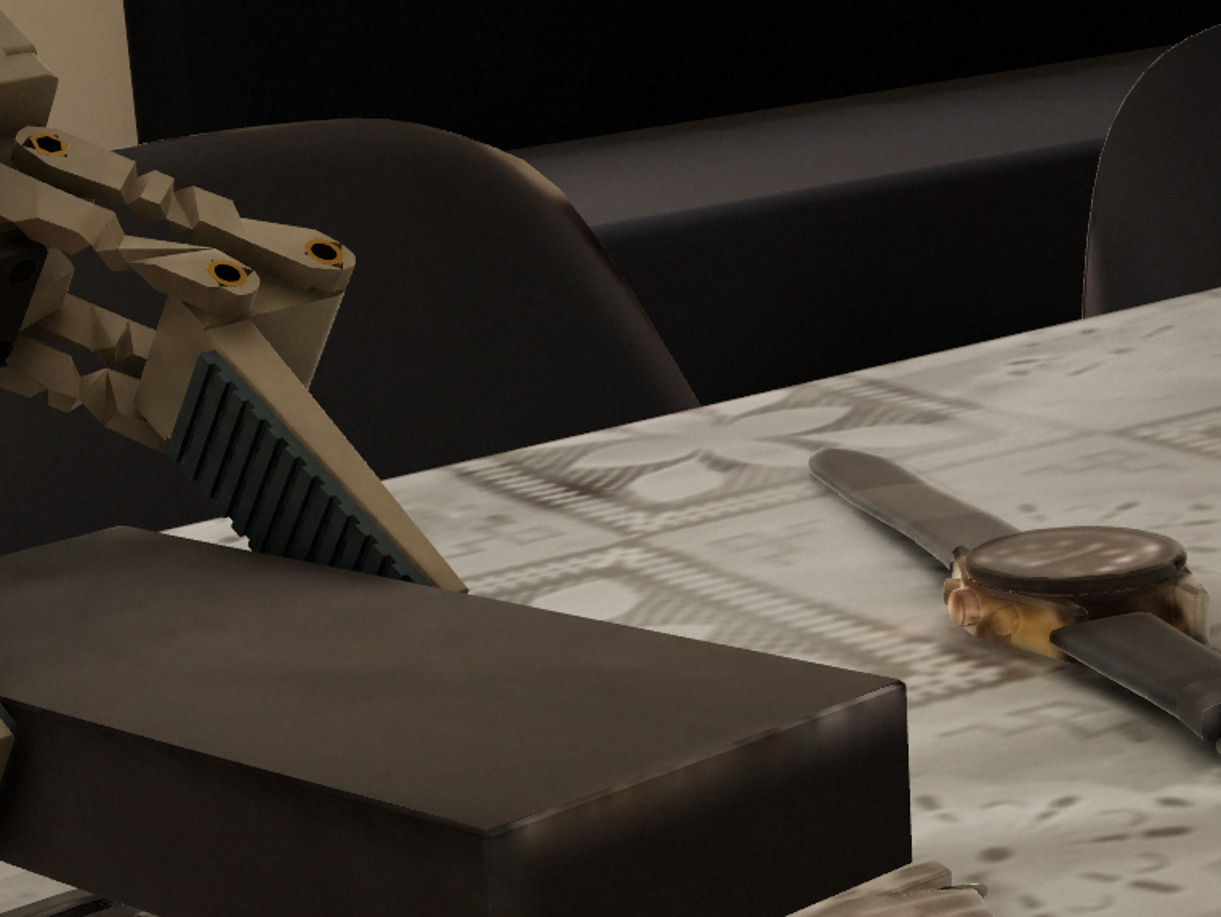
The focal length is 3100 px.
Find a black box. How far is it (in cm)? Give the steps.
Location: (279, 760)
Opposite edges: (12, 719), (855, 886)
Size in the image = sqrt((855 - 12)^2 + (886 - 719)^2) = 859 px
True size ≈ 10.2 cm
Distance from the camera = focal length * true size / size in the image = 3100 * 10.2 / 859 = 36.8 cm
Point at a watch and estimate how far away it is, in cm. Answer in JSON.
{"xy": [1154, 609], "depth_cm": 59.2}
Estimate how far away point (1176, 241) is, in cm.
112.5
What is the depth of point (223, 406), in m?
0.443
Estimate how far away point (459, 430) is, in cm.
101.3
